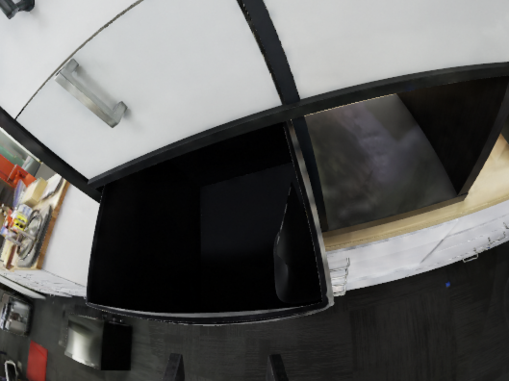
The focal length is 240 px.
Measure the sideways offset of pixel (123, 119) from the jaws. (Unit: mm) That's 124 mm left.
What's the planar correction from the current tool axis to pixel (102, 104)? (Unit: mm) Move the gripper 128 mm left and 201 mm up.
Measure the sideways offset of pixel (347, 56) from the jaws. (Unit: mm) That's 120 mm right.
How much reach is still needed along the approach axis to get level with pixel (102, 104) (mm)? 88 mm from the fingertips.
